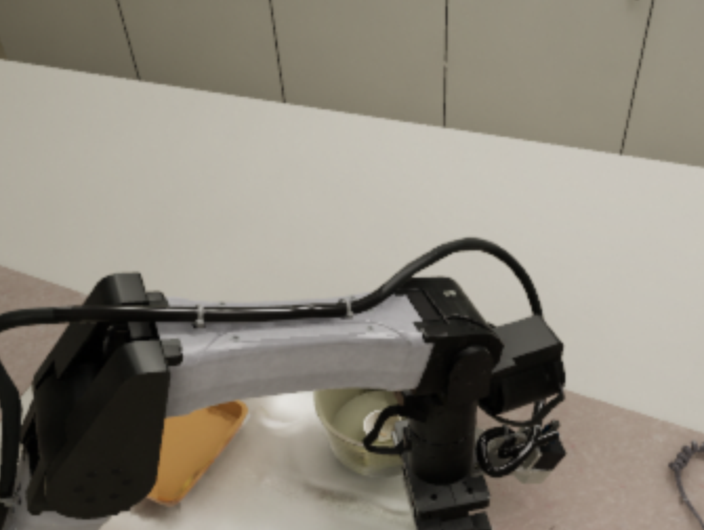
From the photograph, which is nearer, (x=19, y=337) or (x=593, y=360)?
(x=593, y=360)

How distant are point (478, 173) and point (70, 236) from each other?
25.86 inches

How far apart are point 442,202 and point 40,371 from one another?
2.719ft

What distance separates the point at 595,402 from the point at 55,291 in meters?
0.758

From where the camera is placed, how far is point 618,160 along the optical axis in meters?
1.306

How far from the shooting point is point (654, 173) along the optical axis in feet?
4.175

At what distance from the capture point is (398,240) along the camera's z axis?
117.7 centimetres

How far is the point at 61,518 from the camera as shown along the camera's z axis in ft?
1.611

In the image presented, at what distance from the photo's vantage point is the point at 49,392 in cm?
49.2

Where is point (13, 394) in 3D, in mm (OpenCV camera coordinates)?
(-205, 79, 483)

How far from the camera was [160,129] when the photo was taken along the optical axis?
146.3 centimetres

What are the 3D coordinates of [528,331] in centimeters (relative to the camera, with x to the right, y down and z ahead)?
(14.2, 5.3, 61.2)

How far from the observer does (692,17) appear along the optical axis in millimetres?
2167

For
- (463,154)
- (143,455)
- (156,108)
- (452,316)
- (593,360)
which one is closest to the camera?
(143,455)

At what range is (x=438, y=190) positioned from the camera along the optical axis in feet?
4.168

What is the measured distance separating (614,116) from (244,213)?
1596 mm

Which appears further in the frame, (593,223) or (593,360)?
(593,223)

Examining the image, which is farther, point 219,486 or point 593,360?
point 593,360

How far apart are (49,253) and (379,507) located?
67.2 cm

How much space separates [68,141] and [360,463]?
90.5 cm

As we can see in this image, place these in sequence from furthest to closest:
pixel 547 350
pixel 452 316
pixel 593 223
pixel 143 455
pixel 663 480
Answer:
pixel 593 223, pixel 663 480, pixel 547 350, pixel 452 316, pixel 143 455

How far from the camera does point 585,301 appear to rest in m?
1.051

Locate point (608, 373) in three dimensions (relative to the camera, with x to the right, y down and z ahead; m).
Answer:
(0.324, 0.136, 0.950)
